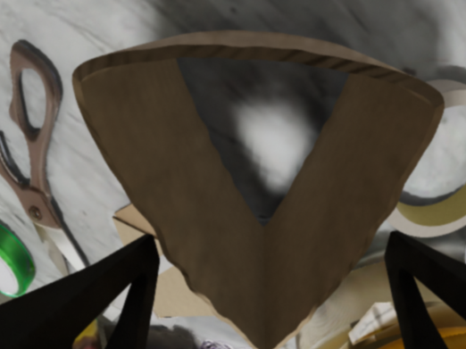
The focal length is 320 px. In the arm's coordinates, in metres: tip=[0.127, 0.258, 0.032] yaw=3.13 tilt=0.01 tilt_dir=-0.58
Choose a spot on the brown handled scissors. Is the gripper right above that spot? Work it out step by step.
Brown handled scissors: pixel (52, 231)
Where the gripper would land: (270, 163)
Error right in the picture ≈ -0.164 m
Error up in the picture ≈ -0.054 m
Picture right, in the arm's axes = (cos(yaw), sin(yaw)) = (cos(3.13), sin(3.13)) = (-1.000, 0.012)
Picture up, in the arm's axes = (-sin(yaw), cos(yaw)) = (-0.012, -1.000)
Move = error right · picture right + error up · picture up = -0.164 · (-1.000, 0.012) + (-0.054) · (-0.012, -1.000) = (0.165, 0.052) m
Target = tip + move = (0.127, 0.258) + (0.165, 0.052) = (0.292, 0.310) m
Distance to move = √(0.165² + 0.052²) = 0.173 m
Lined up (within 0.02 m)? 0.173 ≥ 0.02, so no
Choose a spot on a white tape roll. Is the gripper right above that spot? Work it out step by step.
White tape roll: pixel (448, 210)
Where the gripper would land: (270, 163)
Error right in the picture ≈ 0.116 m
Error up in the picture ≈ -0.030 m
Picture right, in the arm's axes = (cos(yaw), sin(yaw)) = (cos(3.13), sin(3.13)) = (-1.000, 0.012)
Picture up, in the arm's axes = (-sin(yaw), cos(yaw)) = (-0.012, -1.000)
Move = error right · picture right + error up · picture up = 0.116 · (-1.000, 0.012) + (-0.030) · (-0.012, -1.000) = (-0.116, 0.031) m
Target = tip + move = (0.127, 0.258) + (-0.116, 0.031) = (0.011, 0.289) m
Distance to move = √((-0.116)² + 0.031²) = 0.120 m
Lined up (within 0.02 m)? 0.120 ≥ 0.02, so no
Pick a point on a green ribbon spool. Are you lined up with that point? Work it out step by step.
Green ribbon spool: pixel (3, 251)
Where the gripper would land: (270, 163)
Error right in the picture ≈ -0.220 m
Error up in the picture ≈ -0.069 m
Picture right, in the arm's axes = (cos(yaw), sin(yaw)) = (cos(3.13), sin(3.13)) = (-1.000, 0.012)
Picture up, in the arm's axes = (-sin(yaw), cos(yaw)) = (-0.012, -1.000)
Move = error right · picture right + error up · picture up = -0.220 · (-1.000, 0.012) + (-0.069) · (-0.012, -1.000) = (0.221, 0.066) m
Target = tip + move = (0.127, 0.258) + (0.221, 0.066) = (0.348, 0.324) m
Distance to move = √(0.221² + 0.066²) = 0.231 m
Lined up (within 0.02 m)? 0.231 ≥ 0.02, so no
